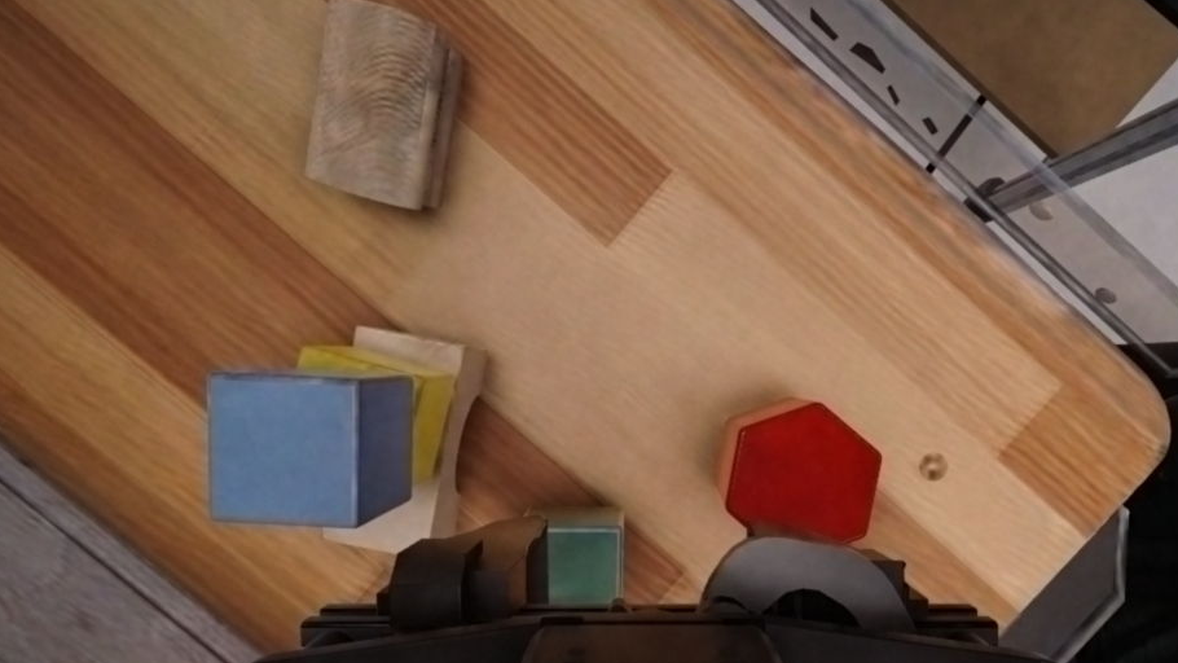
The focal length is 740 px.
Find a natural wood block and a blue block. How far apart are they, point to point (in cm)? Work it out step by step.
Natural wood block: pixel (401, 146), depth ≈ 19.5 cm
Blue block: pixel (289, 438), depth ≈ 14.0 cm
Offset across the image ≈ 7.6 cm
Depth offset = 19.5 - 14.0 = 5.5 cm
Straight-line distance = sqrt(offset across the image^2 + depth offset^2) = sqrt(7.6^2 + 5.5^2) = 9.4 cm
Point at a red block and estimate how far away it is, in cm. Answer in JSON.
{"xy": [799, 448], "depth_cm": 19.0}
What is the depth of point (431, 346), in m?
0.197
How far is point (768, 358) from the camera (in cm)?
22.7
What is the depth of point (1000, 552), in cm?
23.3
